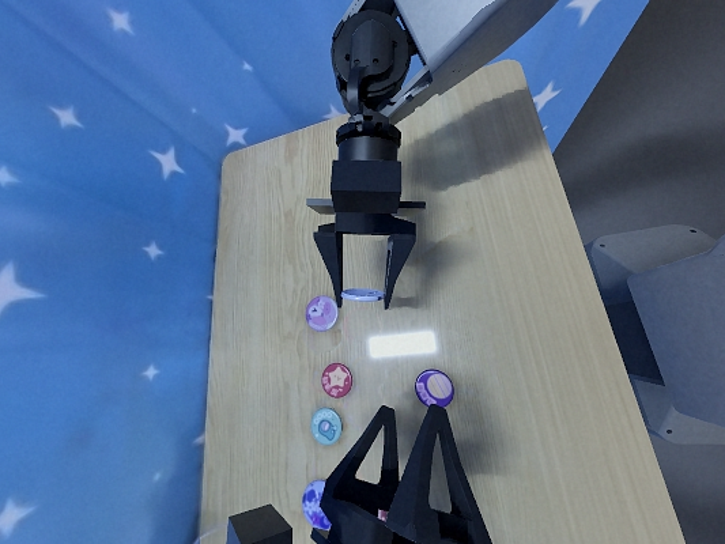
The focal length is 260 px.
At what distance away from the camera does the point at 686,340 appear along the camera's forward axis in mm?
275

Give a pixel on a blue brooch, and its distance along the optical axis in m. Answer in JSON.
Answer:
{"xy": [325, 418], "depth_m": 0.385}

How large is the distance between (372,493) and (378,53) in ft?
1.156

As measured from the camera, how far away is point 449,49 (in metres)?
0.189

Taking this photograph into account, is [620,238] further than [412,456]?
Yes

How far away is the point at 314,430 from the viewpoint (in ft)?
1.264

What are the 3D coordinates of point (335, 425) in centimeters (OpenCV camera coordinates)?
(-4.0, 22.2, 37.9)

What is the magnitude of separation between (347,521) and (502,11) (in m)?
0.354

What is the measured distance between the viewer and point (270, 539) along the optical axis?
126 millimetres

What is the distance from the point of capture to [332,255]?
9.14 inches

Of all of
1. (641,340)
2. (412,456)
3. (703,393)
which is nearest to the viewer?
(412,456)

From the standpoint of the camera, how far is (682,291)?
271 mm

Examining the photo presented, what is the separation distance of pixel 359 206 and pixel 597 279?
79.8 cm

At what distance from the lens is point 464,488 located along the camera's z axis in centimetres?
16.8

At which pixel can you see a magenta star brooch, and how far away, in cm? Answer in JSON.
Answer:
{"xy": [335, 374], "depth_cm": 39.5}

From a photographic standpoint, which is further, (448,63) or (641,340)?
(641,340)

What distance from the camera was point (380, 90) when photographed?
218mm

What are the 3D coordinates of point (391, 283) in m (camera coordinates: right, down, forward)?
(0.026, 0.011, 0.246)

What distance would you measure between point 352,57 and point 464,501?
0.326 meters
